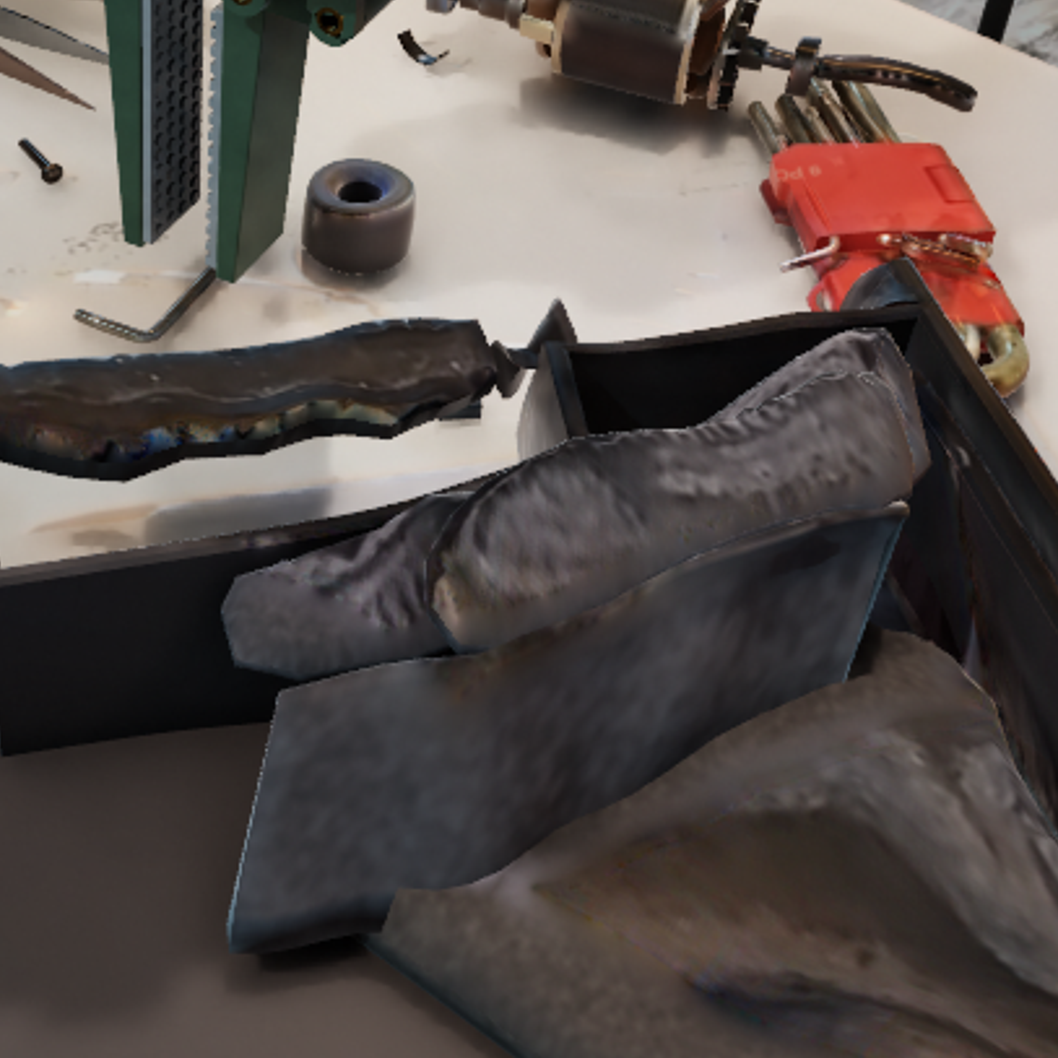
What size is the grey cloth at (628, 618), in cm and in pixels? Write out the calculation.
Actual span: about 12.2 cm
Edges: (260, 775), (904, 501)
Apparent span = sqrt((904 - 260)^2 + (775 - 501)^2) = 700 px
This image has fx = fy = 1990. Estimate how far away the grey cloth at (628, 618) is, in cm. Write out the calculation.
Depth = focal length * actual span / apparent span = 1990 * 12.2 / 700 = 34.7 cm
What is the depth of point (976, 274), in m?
0.479
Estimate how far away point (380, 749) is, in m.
0.325
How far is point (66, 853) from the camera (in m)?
0.341
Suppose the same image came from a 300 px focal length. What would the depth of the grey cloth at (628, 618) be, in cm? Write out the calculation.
Depth = focal length * actual span / apparent span = 300 * 12.2 / 700 = 5.2 cm
